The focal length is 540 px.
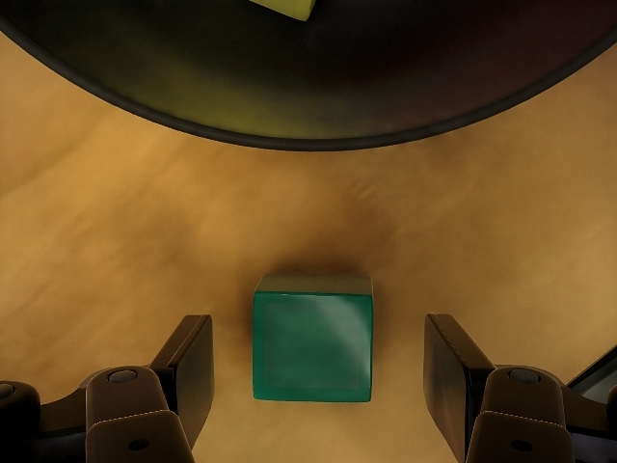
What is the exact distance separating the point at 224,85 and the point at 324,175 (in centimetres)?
4.5

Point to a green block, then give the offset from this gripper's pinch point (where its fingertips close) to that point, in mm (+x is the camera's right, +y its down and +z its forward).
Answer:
(327, 313), offset (3, -8, 7)

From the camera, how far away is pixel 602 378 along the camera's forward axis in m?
0.860

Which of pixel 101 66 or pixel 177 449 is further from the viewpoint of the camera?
pixel 101 66

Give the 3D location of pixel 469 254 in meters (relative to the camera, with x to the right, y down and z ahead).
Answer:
(0.051, 0.007, 0.171)

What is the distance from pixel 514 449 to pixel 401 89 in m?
0.093

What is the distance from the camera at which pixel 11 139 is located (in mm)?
165

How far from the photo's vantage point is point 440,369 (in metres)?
0.121

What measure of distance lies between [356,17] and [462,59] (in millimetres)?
37

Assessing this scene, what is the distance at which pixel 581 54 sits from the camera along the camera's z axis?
0.322 ft

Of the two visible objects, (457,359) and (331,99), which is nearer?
(457,359)

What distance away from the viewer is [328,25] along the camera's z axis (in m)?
0.156

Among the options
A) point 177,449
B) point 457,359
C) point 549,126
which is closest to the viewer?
point 177,449

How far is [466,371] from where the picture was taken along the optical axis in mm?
103

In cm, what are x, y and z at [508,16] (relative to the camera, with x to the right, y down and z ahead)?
(5.1, -5.4, 13.6)

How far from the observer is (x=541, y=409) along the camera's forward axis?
3.23 inches

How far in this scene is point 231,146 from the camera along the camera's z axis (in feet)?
0.544
